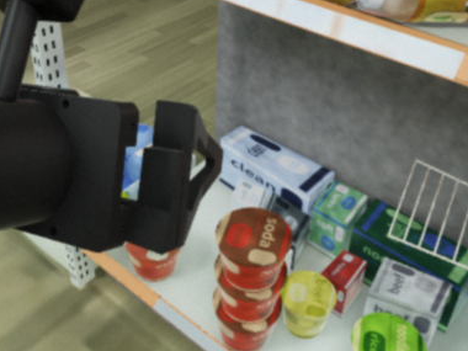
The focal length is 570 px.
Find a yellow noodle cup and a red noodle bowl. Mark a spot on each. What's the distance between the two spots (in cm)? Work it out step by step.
Yellow noodle cup: pixel (304, 291), depth ≈ 122.0 cm
Red noodle bowl: pixel (265, 246), depth ≈ 104.3 cm
Difference in the image plane ≈ 16.9 cm
Depth difference = 122.0 - 104.3 = 17.7 cm
Distance = √(difference in the image plane² + depth difference²) = √(16.9² + 17.7²) = 24.5 cm
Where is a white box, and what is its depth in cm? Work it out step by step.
Position in the image: (402, 287)
Edges: (370, 288), (440, 317)
Apparent size = √((440 - 370)² + (317 - 288)²) = 76 px
Physical size ≈ 14.9 cm
Distance = focal length · physical size / apparent size = 570 · 14.9 / 76 = 111.8 cm
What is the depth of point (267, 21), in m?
1.405
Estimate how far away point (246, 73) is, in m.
1.523
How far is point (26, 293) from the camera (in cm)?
147.6
